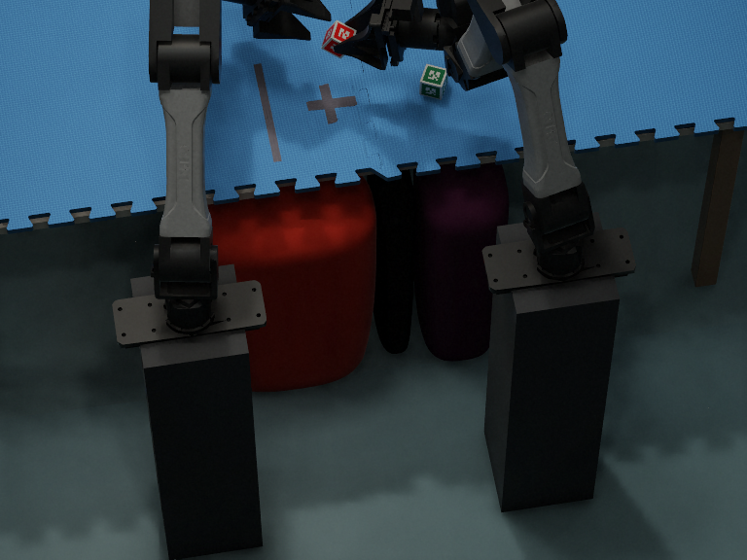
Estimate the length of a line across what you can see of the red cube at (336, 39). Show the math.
Physical size ≈ 4.5 cm
Opposite edges: (329, 53), (345, 25)
Size in pixels = √((345 − 329)² + (53 − 25)²) = 32 px
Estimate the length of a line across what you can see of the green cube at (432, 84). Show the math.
Physical size ≈ 4.5 cm
Opposite edges: (430, 97), (437, 66)
Size in pixels = √((437 − 430)² + (97 − 66)²) = 32 px
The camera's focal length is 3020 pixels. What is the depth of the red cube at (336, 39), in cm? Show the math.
Depth = focal length × physical size / size in pixels = 3020 × 4.5 / 32 = 424.7 cm
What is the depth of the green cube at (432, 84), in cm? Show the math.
Depth = focal length × physical size / size in pixels = 3020 × 4.5 / 32 = 424.7 cm
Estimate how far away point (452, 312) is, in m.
4.497
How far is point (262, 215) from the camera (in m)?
4.276
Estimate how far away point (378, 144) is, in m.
4.254
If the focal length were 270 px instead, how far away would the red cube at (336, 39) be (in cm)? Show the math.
Depth = focal length × physical size / size in pixels = 270 × 4.5 / 32 = 38.0 cm
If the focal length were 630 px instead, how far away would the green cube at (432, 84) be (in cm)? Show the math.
Depth = focal length × physical size / size in pixels = 630 × 4.5 / 32 = 88.6 cm
